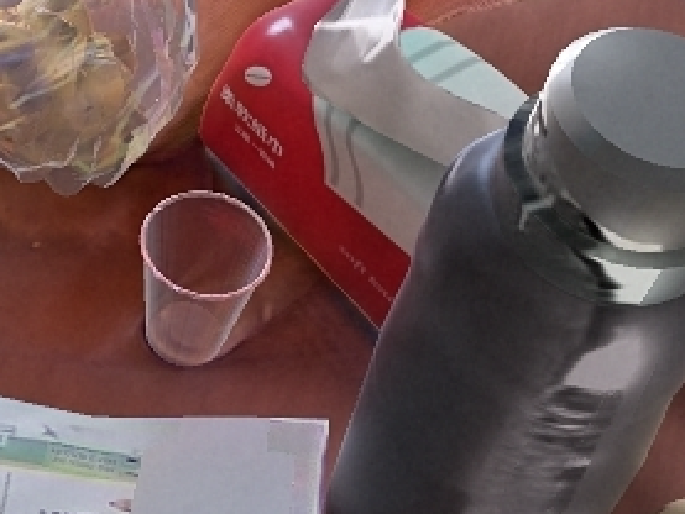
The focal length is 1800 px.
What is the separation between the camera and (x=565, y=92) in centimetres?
61.1

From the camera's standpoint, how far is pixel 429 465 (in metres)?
0.727

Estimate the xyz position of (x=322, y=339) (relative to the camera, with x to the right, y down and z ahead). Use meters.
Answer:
(-0.010, 0.041, 0.900)

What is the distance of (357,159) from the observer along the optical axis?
2.794ft

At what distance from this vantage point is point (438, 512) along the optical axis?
74.2 centimetres

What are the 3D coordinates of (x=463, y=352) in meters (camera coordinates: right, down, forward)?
(0.044, 0.035, 0.674)

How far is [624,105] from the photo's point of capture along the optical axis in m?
0.610

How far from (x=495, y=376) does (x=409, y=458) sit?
0.080 meters

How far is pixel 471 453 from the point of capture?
2.322 feet

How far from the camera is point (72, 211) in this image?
0.914 m

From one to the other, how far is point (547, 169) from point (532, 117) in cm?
2.3

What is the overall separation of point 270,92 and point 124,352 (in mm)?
145

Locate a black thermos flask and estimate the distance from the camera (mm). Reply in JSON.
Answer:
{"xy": [535, 426], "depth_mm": 684}

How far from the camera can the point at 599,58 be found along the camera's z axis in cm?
62.1

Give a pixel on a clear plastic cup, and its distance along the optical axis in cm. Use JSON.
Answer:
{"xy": [231, 240], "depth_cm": 85.9}
